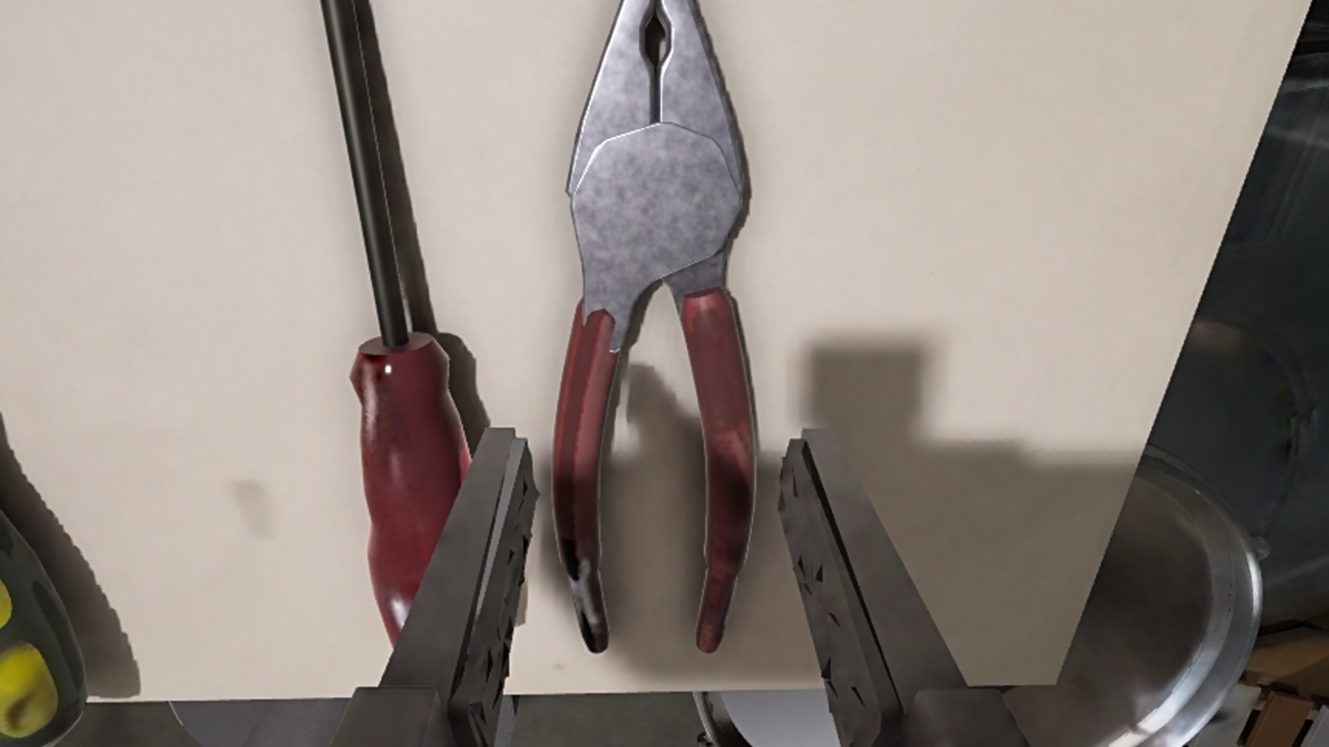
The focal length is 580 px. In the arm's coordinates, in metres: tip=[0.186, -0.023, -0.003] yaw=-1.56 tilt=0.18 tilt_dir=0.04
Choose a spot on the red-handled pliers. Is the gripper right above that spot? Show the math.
Red-handled pliers: at (641, 227)
Spot straight below the gripper: (649, 327)
Offset right in the image ≈ -0.002 m
Offset up in the image ≈ 0.027 m
Image right, in the arm's axes = (cos(yaw), sin(yaw)) = (cos(-1.56), sin(-1.56)) = (0.011, -1.000)
Image up, in the arm's axes = (-sin(yaw), cos(yaw)) = (1.000, 0.011)
Move = offset right · image right + offset up · image up = -0.002 · (0.011, -1.000) + 0.027 · (1.000, 0.011) = (0.027, 0.002) m
New position = tip + move = (0.186, -0.023) + (0.027, 0.002) = (0.213, -0.021) m
Length of the move = √(0.027² + 0.002²) = 0.027 m
Lined up (within 0.02 m)? 0.027 ≥ 0.02, so no
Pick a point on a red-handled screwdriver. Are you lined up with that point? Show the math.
Red-handled screwdriver: at (408, 405)
Spot straight below the gripper: (649, 327)
Offset right in the image ≈ -0.054 m
Offset up in the image ≈ -0.010 m
Image right, in the arm's axes = (cos(yaw), sin(yaw)) = (cos(-1.56), sin(-1.56)) = (0.011, -1.000)
Image up, in the arm's axes = (-sin(yaw), cos(yaw)) = (1.000, 0.011)
Move = offset right · image right + offset up · image up = -0.054 · (0.011, -1.000) + (-0.010) · (1.000, 0.011) = (-0.011, 0.054) m
New position = tip + move = (0.186, -0.023) + (-0.011, 0.054) = (0.175, 0.031) m
Length of the move = √((-0.011)² + 0.054²) = 0.055 m
Lined up (within 0.02 m)? 0.055 ≥ 0.02, so no
